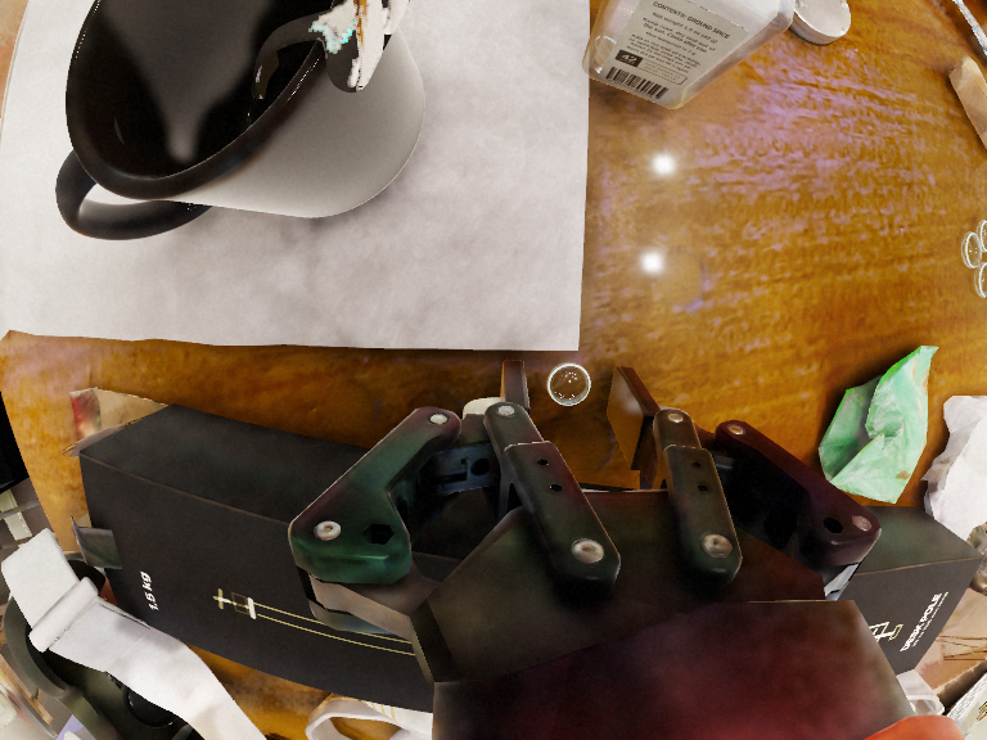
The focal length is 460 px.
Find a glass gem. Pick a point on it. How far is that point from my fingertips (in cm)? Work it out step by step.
Where the fingertips would meet: pixel (565, 384), depth ≈ 17.4 cm
Glass gem: pixel (575, 388), depth ≈ 17.6 cm
Ahead = object depth − fingertip depth = 17.6 − 17.4 = 0.2 cm
Right of the fingertips ≈ 0.4 cm
Down from the fingertips ≈ 0.2 cm
Distance = √(ahead² + right² + down²) = √(0.2² + 0.4² + 0.2²) = 0.5 cm
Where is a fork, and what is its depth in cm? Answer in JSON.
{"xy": [354, 58], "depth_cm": 5.2}
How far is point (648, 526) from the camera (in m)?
0.09
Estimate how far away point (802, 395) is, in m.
0.18
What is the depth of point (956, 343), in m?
0.18
